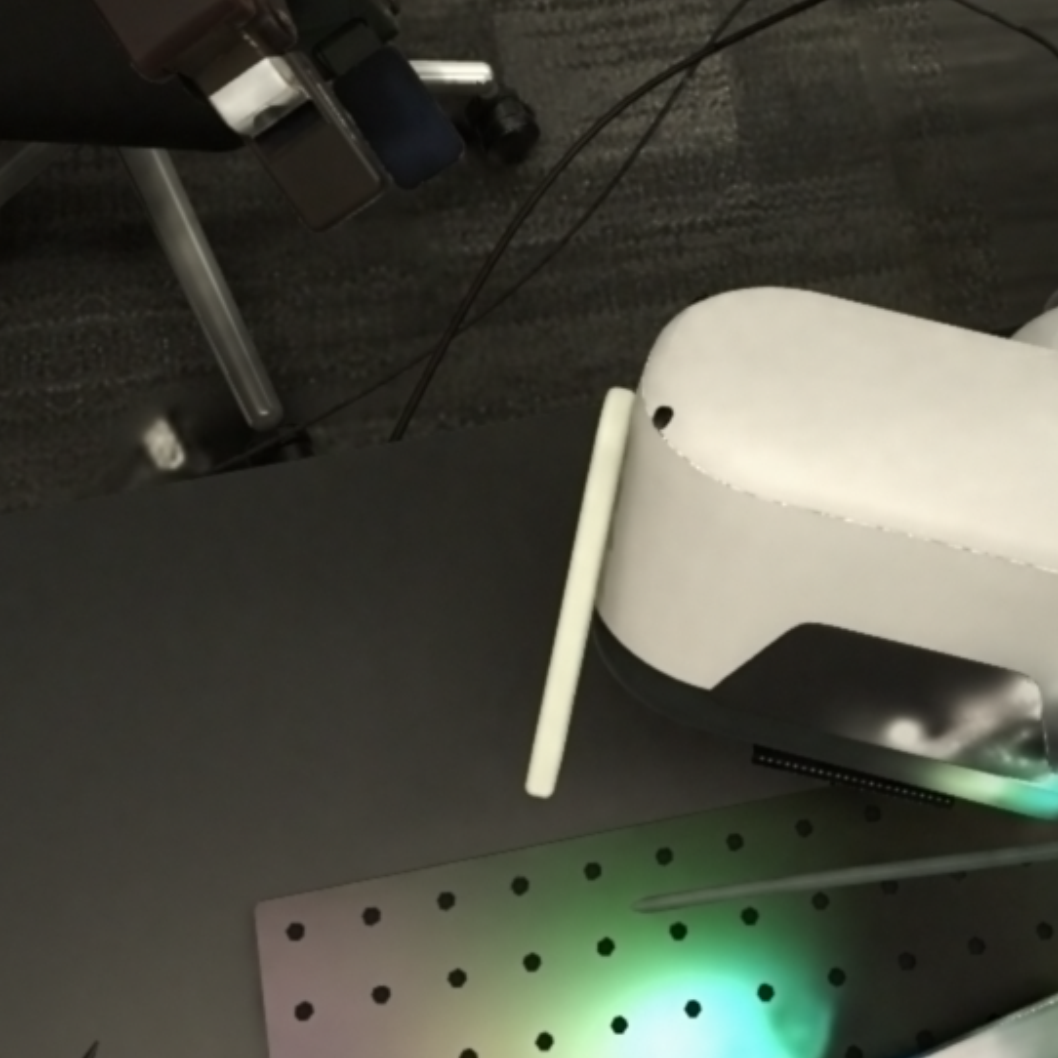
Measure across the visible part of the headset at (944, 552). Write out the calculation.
Actual size ≈ 12.7 cm
Endpoints: (887, 778), (999, 337)
Size in the image = √((999 − 887)² + (778 − 337)²) = 455 px
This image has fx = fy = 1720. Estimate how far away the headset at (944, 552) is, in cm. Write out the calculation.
Depth = focal length × actual size ÷ size in the image = 1720 × 12.7 ÷ 455 = 48.0 cm
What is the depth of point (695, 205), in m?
1.561
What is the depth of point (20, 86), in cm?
99.1
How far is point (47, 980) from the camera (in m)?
0.576
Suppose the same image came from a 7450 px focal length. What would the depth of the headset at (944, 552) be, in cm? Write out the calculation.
Depth = focal length × actual size ÷ size in the image = 7450 × 12.7 ÷ 455 = 207.9 cm
